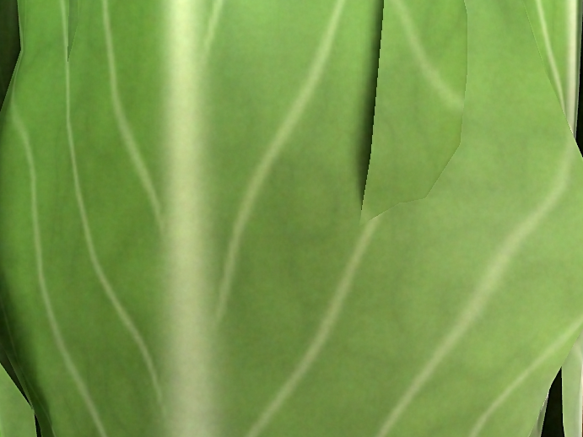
What's the camera's distance to pixel x=433, y=130?
Answer: 47 millimetres
Is it more than 100 millimetres from the camera to pixel x=408, y=332?
Answer: no
Next, the distance between pixel x=408, y=332 and pixel x=186, y=132.
Answer: 26 millimetres
